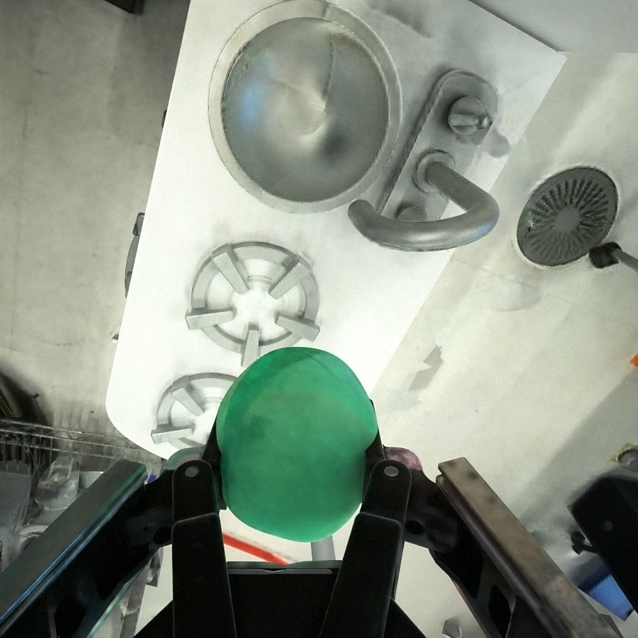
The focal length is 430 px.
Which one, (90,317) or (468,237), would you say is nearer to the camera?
(468,237)

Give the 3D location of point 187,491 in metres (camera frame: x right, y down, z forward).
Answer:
(-0.038, 0.049, 0.124)

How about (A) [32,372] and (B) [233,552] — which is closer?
(A) [32,372]

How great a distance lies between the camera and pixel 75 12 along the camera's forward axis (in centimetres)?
66.6

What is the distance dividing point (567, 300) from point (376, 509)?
111.2cm

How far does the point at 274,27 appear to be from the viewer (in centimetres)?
33.8

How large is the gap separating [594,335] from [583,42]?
0.979 metres

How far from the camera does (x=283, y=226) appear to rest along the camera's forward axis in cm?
41.9

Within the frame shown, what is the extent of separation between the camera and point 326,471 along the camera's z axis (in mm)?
135

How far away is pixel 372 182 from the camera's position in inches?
15.92

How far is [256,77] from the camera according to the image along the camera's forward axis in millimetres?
382

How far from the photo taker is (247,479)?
0.135 metres

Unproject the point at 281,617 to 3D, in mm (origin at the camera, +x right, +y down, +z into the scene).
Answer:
(-8, 64, 94)

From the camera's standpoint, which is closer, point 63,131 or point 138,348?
point 138,348

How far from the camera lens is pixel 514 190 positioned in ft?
2.932

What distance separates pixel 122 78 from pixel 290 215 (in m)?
0.518

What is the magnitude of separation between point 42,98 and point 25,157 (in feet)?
0.357
